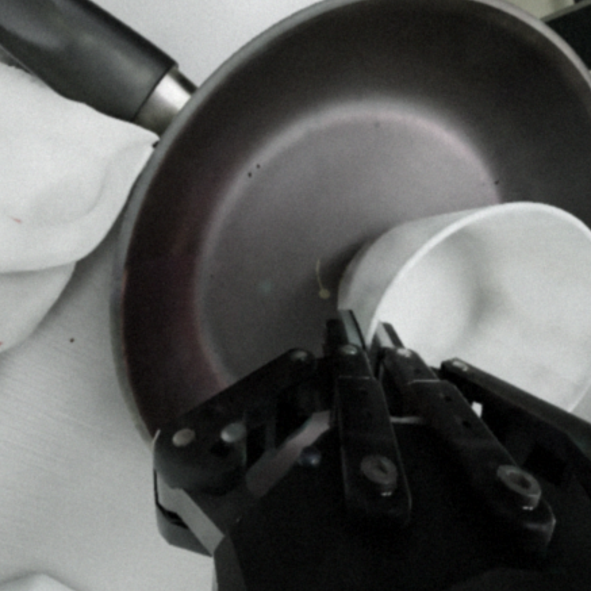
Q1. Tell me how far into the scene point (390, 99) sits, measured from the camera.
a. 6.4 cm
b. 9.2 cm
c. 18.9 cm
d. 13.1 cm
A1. c.

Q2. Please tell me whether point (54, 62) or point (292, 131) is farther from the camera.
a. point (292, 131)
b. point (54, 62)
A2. a.

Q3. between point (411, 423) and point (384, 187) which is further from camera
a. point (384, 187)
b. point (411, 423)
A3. a.

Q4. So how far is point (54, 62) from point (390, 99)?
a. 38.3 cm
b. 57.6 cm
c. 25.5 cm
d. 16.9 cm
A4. d.

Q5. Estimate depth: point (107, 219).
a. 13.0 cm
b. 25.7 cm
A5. a.

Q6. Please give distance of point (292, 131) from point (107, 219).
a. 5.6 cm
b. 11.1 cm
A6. b.

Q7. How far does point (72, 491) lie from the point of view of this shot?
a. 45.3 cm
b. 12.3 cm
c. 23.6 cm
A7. c.

